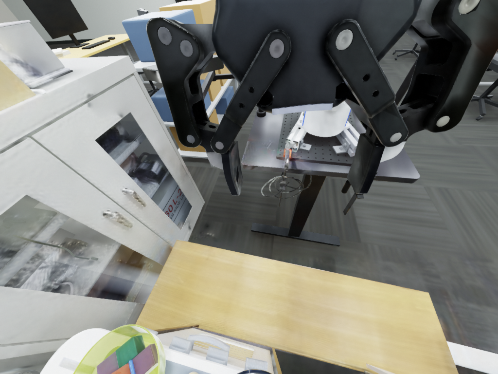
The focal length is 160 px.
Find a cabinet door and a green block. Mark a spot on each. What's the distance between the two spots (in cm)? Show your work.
Cabinet door: pixel (96, 147), depth ≈ 57.2 cm
Green block: pixel (138, 345), depth ≈ 25.0 cm
Offset in the image plane ≈ 52.6 cm
Depth offset = 57.2 - 25.0 = 32.2 cm
Distance = √(offset in the image plane² + depth offset²) = √(52.6² + 32.2²) = 61.7 cm
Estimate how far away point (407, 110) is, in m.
0.09
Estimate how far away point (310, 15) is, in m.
0.07
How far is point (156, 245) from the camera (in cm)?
92.2
